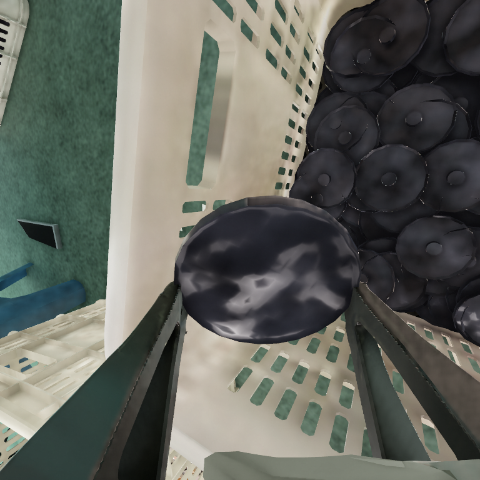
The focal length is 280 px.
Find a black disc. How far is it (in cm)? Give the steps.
Position in the image: (234, 280)
Edge pixels: (174, 276), (359, 263)
Apparent span = sqrt((359 - 174)^2 + (276 - 263)^2) = 185 px
Physical span ≈ 6.5 cm
Distance from the camera = focal length * physical span / apparent span = 280 * 6.5 / 185 = 9.8 cm
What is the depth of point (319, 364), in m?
0.21
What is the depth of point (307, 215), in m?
0.09
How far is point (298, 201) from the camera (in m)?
0.09
